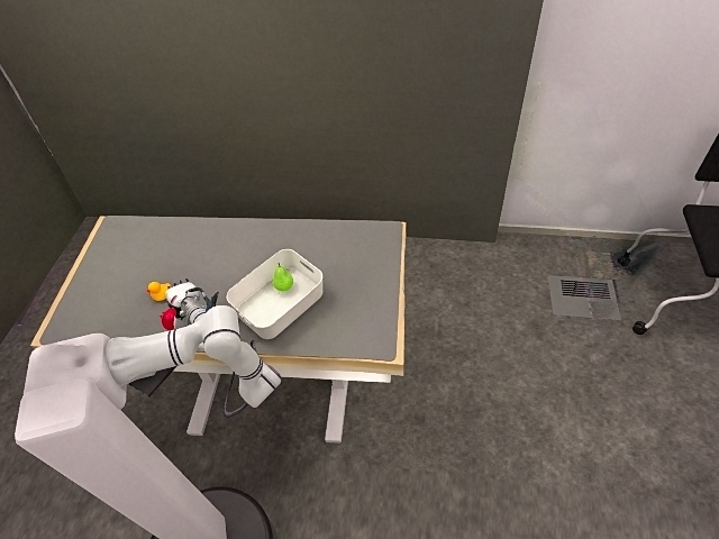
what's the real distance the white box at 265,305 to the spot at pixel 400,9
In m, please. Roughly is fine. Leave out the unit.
1.3

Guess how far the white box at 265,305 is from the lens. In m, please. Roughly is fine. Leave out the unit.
1.8

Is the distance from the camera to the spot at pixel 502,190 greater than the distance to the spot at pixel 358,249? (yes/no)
yes

